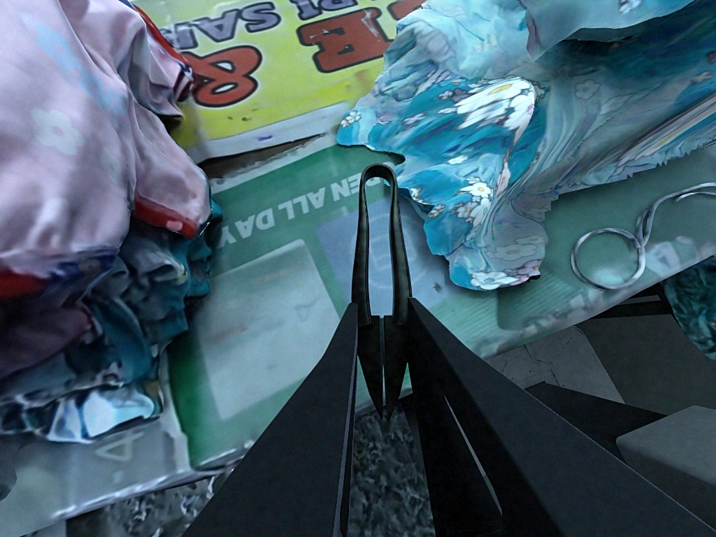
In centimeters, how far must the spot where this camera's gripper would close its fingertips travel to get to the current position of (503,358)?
78.9

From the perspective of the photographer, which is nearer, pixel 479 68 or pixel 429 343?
pixel 429 343

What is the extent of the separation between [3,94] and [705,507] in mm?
690

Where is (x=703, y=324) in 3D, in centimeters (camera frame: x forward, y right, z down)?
(50.9, 77.9, 12.7)

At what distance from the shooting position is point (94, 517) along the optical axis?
793mm

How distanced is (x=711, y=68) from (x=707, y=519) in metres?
0.508

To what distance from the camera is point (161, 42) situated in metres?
0.264

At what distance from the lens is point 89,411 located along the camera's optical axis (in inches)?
6.31

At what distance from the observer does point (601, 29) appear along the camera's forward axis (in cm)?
12.8

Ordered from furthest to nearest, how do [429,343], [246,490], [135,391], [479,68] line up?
[479,68], [135,391], [429,343], [246,490]

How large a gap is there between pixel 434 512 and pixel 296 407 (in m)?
0.057

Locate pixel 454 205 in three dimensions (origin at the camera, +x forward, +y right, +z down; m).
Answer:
(0.176, 0.075, -0.049)

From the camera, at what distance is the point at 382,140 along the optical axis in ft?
0.807

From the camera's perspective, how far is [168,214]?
0.158 metres

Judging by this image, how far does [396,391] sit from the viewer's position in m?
0.080

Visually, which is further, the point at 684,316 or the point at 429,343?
the point at 684,316

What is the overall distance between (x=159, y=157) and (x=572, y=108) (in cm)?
30.4

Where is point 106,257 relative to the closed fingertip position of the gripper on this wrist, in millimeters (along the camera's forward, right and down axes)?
(2, -114, -22)

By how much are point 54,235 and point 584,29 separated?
28.1 cm

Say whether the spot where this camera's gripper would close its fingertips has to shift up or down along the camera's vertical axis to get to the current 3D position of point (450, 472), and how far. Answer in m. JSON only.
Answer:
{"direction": "down", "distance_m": 0.039}

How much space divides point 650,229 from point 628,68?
0.148 m

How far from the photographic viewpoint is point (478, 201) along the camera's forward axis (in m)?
0.171

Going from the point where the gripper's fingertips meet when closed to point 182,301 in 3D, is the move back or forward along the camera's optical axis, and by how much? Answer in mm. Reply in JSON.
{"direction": "forward", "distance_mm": 90}

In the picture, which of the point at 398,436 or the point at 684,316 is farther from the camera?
the point at 398,436

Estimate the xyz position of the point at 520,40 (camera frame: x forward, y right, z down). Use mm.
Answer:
(194, 140, -196)

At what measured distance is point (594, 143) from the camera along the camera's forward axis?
179 millimetres

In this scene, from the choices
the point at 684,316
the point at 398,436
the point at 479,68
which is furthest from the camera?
the point at 398,436
